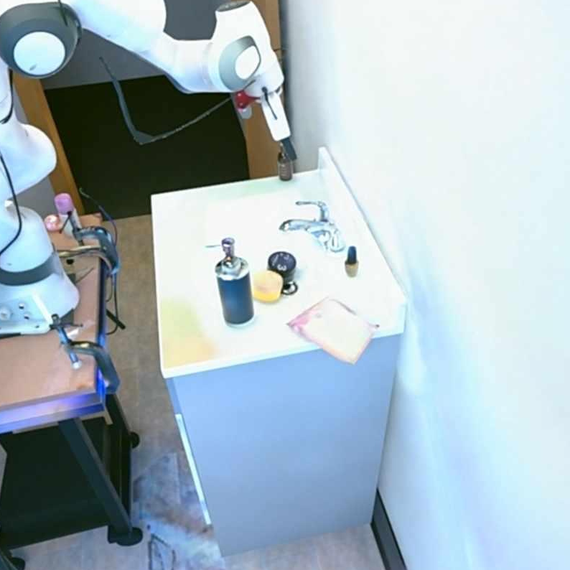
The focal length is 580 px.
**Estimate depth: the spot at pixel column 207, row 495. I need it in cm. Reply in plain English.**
It's roughly 141.4 centimetres from the lens.

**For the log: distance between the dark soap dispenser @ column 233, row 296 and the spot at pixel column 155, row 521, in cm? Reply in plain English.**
Straight line: 102.9 centimetres.

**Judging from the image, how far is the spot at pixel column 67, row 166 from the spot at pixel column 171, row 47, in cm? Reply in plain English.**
191.1 centimetres or so.

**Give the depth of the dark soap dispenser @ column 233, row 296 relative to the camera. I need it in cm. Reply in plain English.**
Its depth is about 107.3 centimetres.

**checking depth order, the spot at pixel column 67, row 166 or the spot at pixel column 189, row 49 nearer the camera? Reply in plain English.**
The spot at pixel column 189, row 49 is closest.

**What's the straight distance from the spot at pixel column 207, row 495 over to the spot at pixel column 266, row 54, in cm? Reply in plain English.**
The distance is about 102.6 centimetres.

